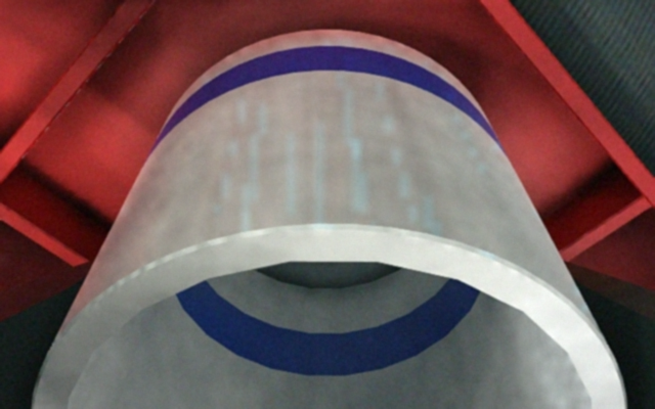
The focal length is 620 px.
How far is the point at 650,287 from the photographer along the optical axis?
0.124 m

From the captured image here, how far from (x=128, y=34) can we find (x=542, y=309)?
0.248 ft

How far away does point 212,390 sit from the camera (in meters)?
0.089

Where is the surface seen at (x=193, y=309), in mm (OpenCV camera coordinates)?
(-20, 16, 94)

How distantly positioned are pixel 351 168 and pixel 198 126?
0.024 m

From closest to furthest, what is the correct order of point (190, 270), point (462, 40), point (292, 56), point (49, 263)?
point (190, 270) → point (292, 56) → point (462, 40) → point (49, 263)

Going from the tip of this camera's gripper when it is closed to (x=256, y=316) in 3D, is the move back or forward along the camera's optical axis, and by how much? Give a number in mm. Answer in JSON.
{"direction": "forward", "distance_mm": 21}

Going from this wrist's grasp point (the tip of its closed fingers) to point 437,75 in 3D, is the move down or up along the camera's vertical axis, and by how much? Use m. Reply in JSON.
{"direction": "up", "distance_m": 0.027}

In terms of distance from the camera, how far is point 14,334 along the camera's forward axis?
58mm

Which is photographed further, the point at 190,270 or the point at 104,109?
the point at 104,109

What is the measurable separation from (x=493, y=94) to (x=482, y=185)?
0.162 ft

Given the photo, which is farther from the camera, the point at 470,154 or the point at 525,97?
the point at 525,97

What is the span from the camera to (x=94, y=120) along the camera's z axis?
4.10 inches

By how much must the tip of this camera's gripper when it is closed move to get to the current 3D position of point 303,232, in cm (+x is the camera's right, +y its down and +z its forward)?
(-0.2, -0.8, -3.8)

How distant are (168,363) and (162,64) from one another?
4.7cm

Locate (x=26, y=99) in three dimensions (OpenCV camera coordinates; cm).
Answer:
(-5.0, -1.7, 10.2)

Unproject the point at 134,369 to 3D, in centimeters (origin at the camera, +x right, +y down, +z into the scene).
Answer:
(-2.3, 2.0, 7.5)

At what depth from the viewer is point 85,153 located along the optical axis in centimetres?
10.8

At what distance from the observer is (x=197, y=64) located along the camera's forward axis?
9.9 cm

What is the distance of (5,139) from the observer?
10.6 cm

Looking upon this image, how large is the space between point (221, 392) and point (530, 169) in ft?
0.211

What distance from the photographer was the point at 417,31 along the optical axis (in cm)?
9.6

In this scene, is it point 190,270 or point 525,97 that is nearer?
point 190,270

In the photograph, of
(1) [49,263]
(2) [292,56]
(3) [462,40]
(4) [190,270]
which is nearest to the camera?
(4) [190,270]

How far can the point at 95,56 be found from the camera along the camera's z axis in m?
0.088

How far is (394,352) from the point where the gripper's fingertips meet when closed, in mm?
24
